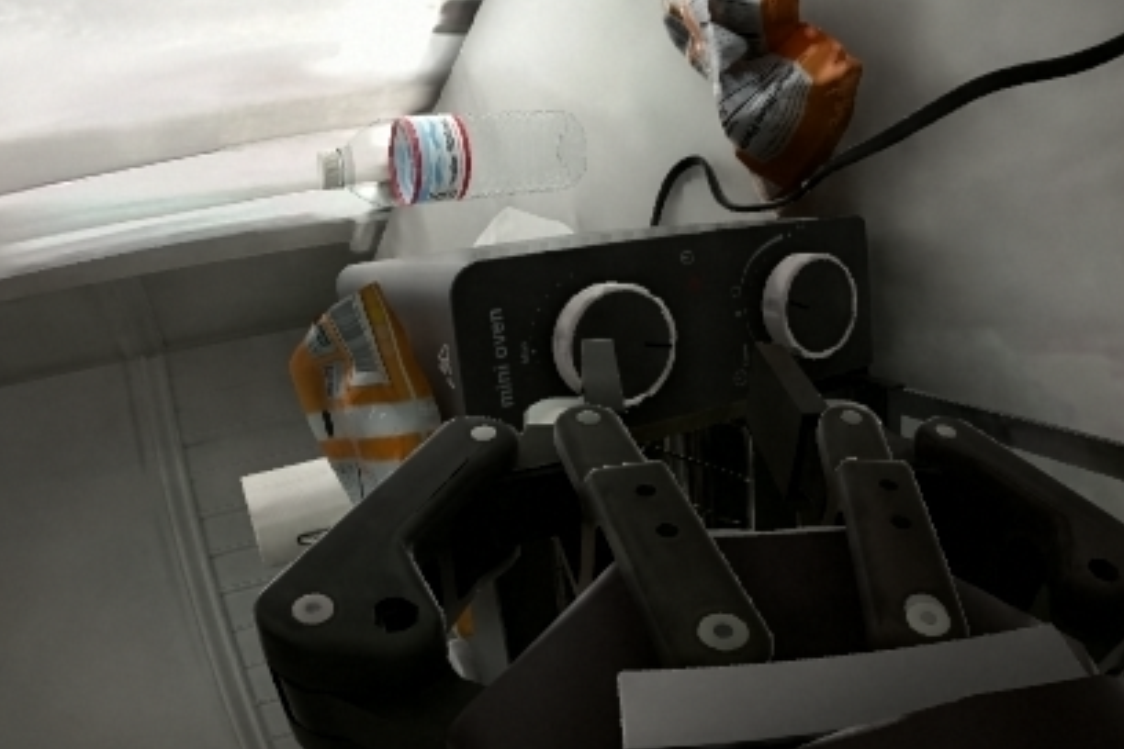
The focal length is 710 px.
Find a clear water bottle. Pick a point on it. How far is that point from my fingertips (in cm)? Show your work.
Where the fingertips would meet: pixel (679, 374), depth: about 17.1 cm
Clear water bottle: pixel (447, 158), depth: about 45.6 cm
Ahead = object depth - fingertip depth = 45.6 - 17.1 = 28.5 cm
Right of the fingertips: about -10.5 cm
Down from the fingertips: about -12.8 cm
Total distance = sqrt(ahead^2 + right^2 + down^2) = sqrt(28.5^2 + (-10.5)^2 + (-12.8)^2) = 33.0 cm
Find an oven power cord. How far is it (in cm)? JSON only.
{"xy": [1026, 70], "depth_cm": 18.4}
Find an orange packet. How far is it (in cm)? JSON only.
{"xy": [789, 108], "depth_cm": 28.1}
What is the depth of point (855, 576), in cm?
8.7
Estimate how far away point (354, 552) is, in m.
0.087
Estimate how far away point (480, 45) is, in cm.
64.5
